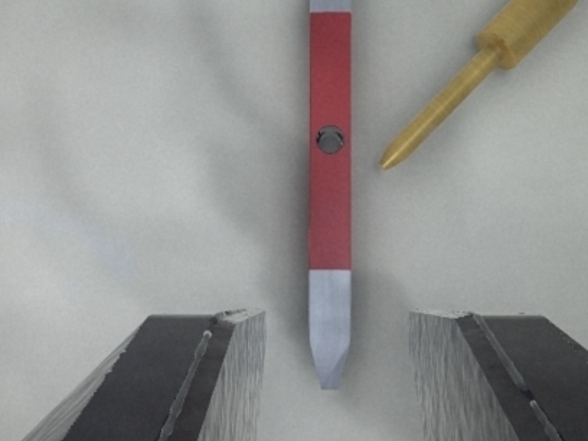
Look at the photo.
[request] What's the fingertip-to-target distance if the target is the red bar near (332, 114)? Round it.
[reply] Looks like 4 cm.
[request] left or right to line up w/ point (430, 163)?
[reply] It's right for point (430, 163).
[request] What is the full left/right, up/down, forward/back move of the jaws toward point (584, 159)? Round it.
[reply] 5 cm right, 2 cm up and 3 cm forward to reach point (584, 159).
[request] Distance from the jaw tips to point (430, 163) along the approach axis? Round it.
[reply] I'd say 3 cm.
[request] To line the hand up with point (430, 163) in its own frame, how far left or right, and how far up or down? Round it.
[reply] To center point (430, 163) on the tool axis, the gripper moves 2 cm right and 2 cm up.
